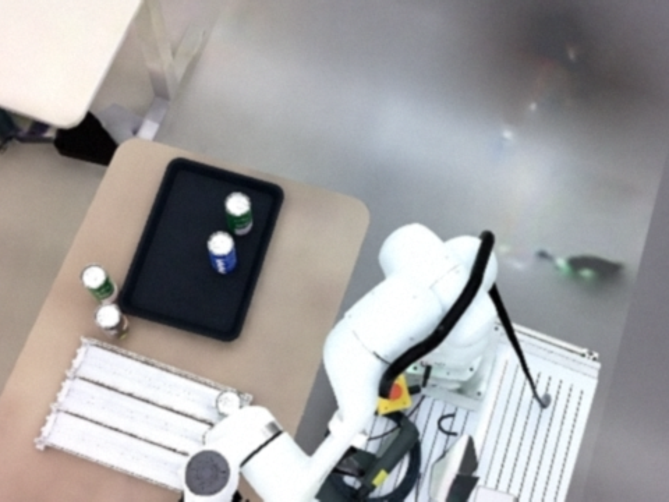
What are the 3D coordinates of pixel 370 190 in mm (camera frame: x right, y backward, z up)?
(122, -2987, 208)

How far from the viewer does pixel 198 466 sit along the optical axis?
1.326 m

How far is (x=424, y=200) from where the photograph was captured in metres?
2.988

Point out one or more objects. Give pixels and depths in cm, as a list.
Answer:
- black soda can (114, 329): 179.6 cm
- enabling switch (397, 446): 195.1 cm
- black serving tray (160, 275): 192.8 cm
- green soda can (237, 226): 190.5 cm

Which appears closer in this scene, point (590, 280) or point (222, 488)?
point (222, 488)

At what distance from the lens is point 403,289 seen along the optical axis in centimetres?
131.5

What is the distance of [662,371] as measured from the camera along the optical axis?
2.854 m

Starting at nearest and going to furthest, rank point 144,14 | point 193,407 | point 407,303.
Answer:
point 407,303 → point 193,407 → point 144,14

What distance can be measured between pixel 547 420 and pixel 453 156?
1.241m

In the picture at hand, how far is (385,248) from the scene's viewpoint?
139.8 centimetres

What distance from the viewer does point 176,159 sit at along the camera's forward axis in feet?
6.532

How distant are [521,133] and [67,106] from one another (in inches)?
65.49

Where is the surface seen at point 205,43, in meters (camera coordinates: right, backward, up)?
(-0.459, -3.118, 0.738)

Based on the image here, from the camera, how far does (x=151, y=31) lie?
8.402 feet

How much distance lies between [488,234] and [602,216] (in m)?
1.685

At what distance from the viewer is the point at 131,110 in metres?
3.023

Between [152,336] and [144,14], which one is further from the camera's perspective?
[144,14]

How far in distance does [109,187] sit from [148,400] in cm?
50.1
